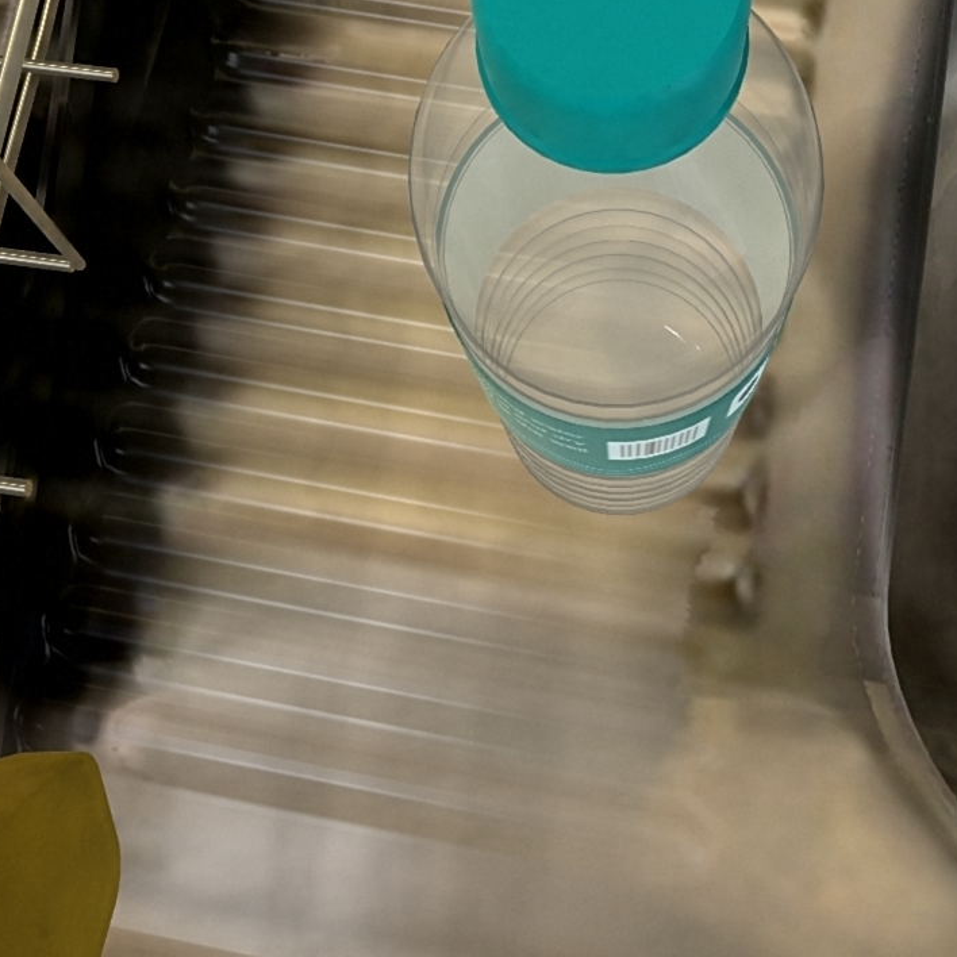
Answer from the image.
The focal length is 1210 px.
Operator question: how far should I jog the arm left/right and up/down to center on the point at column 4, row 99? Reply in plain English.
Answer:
94 millimeters left and 21 millimeters up, then it's aligned.
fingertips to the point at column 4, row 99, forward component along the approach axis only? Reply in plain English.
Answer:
Looks like 119 millimeters.
